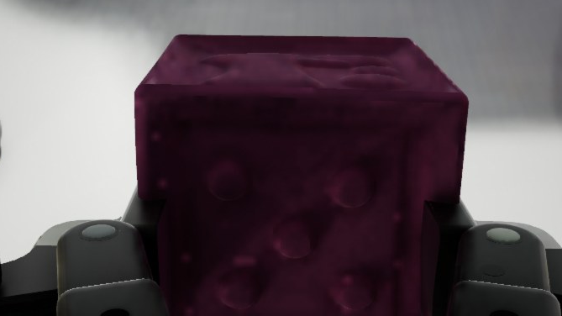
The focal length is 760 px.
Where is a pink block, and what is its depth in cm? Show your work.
Location: (288, 231)
Endpoints: (136, 175), (462, 175)
Span in pixels = 462 - 136 = 326 px
True span ~ 5.4 cm
Distance from the camera = focal length * true span / span in pixels = 760 * 5.4 / 326 = 12.6 cm
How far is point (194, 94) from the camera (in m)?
0.121
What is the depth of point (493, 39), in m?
0.259
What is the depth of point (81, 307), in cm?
8.2
